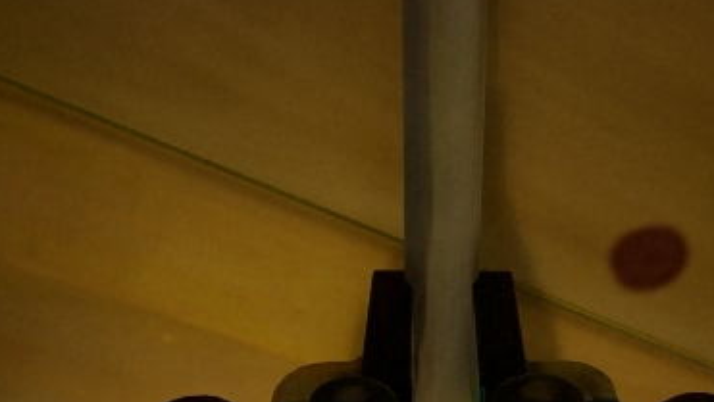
Estimate how far from the lens the spot at [199, 216] is.

22.6 cm.

Taking 40 cm as the threshold, is the spot at [297, 283] beyond it from the camera?

Nope.

Distance, the spot at [255, 379] to the spot at [199, 216]?

4.6 cm.

I want to know how far the spot at [331, 187] is from the camera.

22.5 cm.

